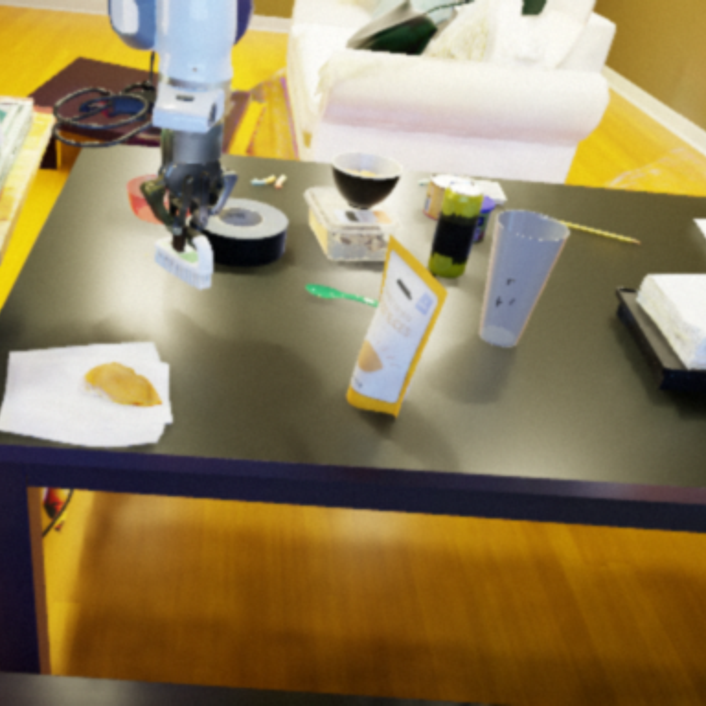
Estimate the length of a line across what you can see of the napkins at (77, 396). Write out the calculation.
True size ≈ 18.8 cm
Edge pixels: (3, 400), (169, 392)
Apparent size = sqrt((169 - 3)^2 + (400 - 392)^2) = 166 px
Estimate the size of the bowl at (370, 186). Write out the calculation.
True size ≈ 10.0 cm
Edge pixels: (335, 181), (398, 181)
Apparent size = 398 - 335 = 63 px
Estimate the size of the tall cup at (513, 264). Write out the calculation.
True size ≈ 18.3 cm
Edge pixels: (480, 336), (538, 213)
Apparent size = sqrt((538 - 480)^2 + (336 - 213)^2) = 136 px
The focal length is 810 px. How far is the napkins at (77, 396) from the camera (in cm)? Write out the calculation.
Distance from the camera = focal length * true size / apparent size = 810 * 18.8 / 166 = 91.7 cm
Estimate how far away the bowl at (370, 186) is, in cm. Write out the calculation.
Distance from the camera = focal length * true size / apparent size = 810 * 10.0 / 63 = 128.6 cm
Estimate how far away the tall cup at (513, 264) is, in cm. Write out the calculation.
Distance from the camera = focal length * true size / apparent size = 810 * 18.3 / 136 = 109.0 cm
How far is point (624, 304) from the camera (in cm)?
119.2
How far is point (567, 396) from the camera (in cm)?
104.2
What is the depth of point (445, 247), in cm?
125.6
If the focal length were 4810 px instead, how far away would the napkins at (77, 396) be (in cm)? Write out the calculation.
Distance from the camera = focal length * true size / apparent size = 4810 * 18.8 / 166 = 544.7 cm
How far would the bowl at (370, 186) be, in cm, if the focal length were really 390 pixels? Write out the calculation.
Distance from the camera = focal length * true size / apparent size = 390 * 10.0 / 63 = 61.9 cm
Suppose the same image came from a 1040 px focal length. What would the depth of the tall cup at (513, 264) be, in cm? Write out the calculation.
Distance from the camera = focal length * true size / apparent size = 1040 * 18.3 / 136 = 139.9 cm
